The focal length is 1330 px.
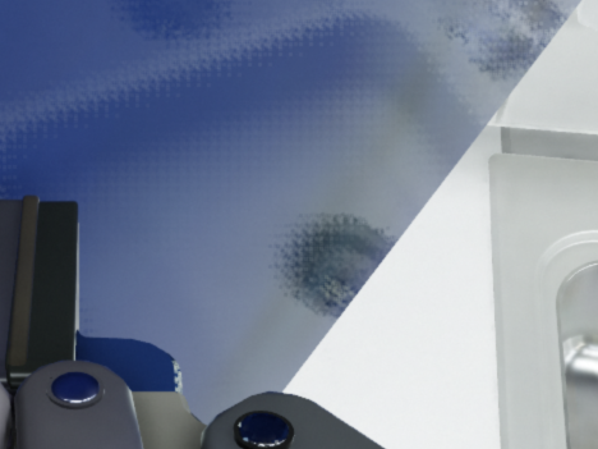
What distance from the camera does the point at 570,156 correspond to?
46.68 inches

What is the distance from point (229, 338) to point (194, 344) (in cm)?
2.2

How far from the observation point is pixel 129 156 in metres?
0.204

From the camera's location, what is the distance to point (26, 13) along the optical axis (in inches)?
6.13

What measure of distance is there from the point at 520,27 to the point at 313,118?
153mm

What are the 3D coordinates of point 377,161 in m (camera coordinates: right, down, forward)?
(0.019, -0.016, 0.341)

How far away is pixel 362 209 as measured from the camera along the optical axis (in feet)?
1.154

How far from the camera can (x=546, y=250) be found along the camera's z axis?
1.120 metres

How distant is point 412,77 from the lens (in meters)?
0.329

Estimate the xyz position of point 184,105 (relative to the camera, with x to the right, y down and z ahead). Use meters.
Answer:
(-0.018, -0.019, 0.213)

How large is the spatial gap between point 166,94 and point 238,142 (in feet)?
0.134

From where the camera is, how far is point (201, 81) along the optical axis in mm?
214

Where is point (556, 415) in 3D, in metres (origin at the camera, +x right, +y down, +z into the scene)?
(0.189, 0.142, 1.040)

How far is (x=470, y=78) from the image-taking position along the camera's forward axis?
0.386 meters

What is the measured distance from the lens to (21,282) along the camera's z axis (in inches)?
5.95

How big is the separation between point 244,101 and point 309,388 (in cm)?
80.6
